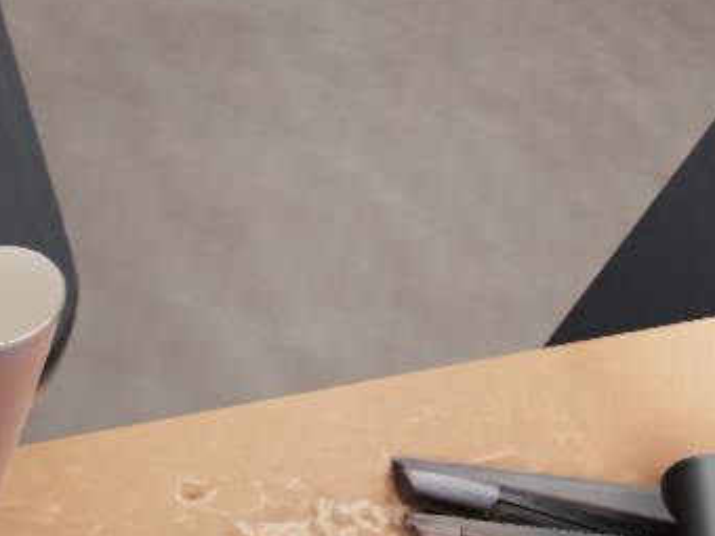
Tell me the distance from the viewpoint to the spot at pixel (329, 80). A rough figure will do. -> 5 ft
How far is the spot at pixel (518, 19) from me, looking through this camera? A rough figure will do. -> 6 ft
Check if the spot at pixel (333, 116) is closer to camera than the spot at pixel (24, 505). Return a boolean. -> False
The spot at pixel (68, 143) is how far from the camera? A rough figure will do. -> 5 ft
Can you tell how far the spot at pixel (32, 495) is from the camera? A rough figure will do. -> 1 ft
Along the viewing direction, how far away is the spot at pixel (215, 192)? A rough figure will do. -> 5 ft
